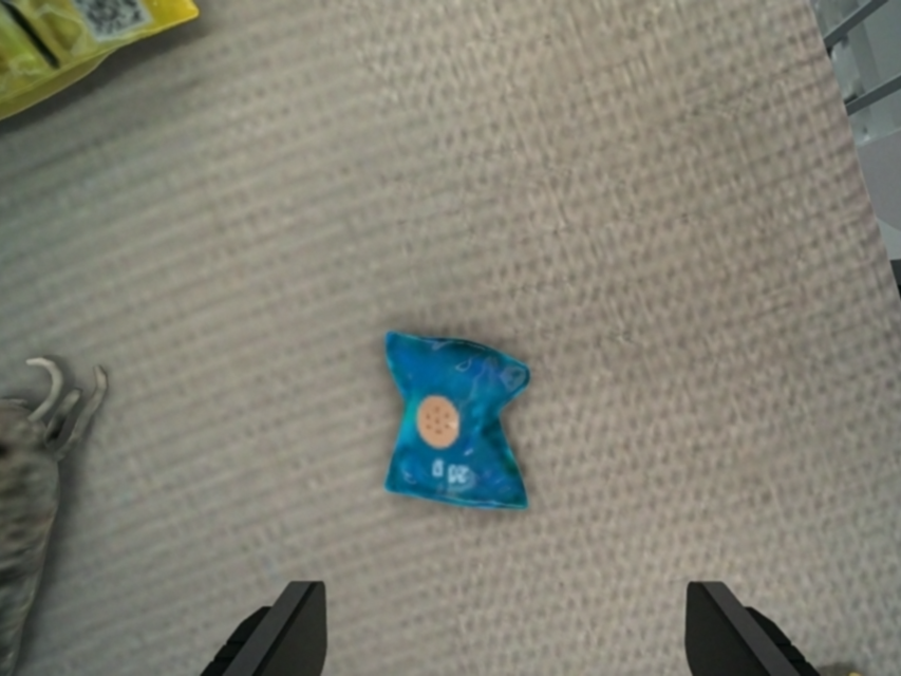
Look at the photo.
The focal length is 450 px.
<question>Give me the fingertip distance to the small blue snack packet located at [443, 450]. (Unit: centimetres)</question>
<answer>Roughly 10.3 centimetres</answer>
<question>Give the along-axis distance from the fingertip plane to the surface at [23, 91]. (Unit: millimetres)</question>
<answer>Roughly 95 millimetres</answer>
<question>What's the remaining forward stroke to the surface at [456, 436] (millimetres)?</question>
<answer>Roughly 98 millimetres</answer>
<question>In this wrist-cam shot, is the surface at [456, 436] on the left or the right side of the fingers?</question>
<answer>Left</answer>
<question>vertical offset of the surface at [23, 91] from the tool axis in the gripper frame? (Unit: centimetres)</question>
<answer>16.4 centimetres up</answer>
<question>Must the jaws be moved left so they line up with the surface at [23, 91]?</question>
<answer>Yes</answer>
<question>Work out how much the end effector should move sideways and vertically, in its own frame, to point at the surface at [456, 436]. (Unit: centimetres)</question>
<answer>2.0 centimetres left and 1.2 centimetres up</answer>
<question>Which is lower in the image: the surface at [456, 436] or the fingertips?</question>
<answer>The fingertips</answer>
